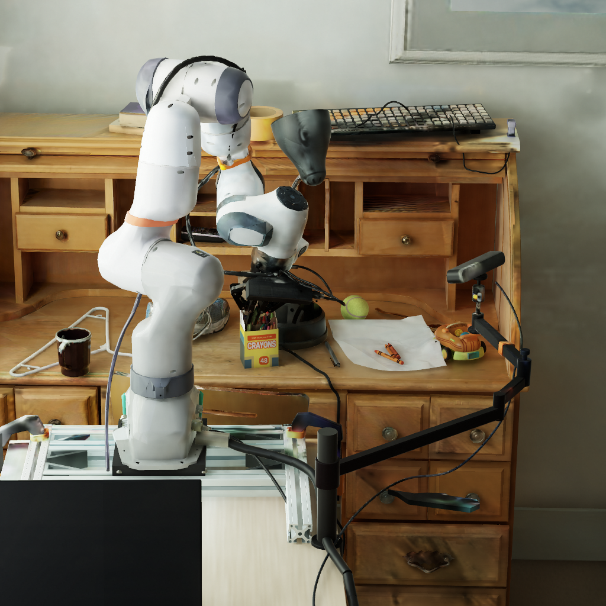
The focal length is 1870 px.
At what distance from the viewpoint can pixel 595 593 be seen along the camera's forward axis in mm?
4527

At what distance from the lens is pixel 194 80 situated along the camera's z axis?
10.967ft

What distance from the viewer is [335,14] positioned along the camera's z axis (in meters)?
4.219

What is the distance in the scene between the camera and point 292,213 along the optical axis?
3.664 meters

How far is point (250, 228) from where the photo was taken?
3.665 m

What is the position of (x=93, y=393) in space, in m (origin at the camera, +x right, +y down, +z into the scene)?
(-0.441, 0.190, 3.941)

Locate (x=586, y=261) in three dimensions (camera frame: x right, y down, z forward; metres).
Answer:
(0.668, -0.097, 4.413)

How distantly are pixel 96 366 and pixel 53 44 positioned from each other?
0.792 meters

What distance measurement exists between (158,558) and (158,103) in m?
0.871

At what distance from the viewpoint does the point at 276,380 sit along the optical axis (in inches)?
153.78

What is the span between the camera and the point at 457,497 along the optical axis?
3.496m

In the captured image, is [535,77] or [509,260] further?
[535,77]

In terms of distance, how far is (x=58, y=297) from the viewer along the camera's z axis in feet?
14.179

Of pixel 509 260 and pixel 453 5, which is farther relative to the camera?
pixel 453 5

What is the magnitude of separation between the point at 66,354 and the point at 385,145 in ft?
2.693

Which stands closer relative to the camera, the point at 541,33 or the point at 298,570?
the point at 298,570

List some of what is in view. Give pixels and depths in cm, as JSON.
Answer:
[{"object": "black desk lamp", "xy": [303, 142], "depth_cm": 386.9}, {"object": "small desk drawer", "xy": [409, 229], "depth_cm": 413.9}, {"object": "dark brown mug", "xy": [80, 351], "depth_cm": 387.8}, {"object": "keyboard", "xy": [424, 118], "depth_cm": 412.2}, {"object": "white paper", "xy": [411, 333], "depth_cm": 411.3}, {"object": "orange toy", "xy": [472, 348], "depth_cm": 397.6}]

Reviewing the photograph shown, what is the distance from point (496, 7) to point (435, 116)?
29.5cm
